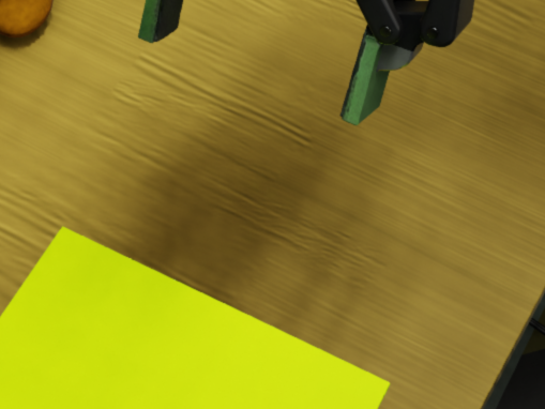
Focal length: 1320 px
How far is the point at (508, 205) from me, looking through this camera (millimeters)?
785
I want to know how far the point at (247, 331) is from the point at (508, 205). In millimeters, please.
238
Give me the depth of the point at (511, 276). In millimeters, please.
761
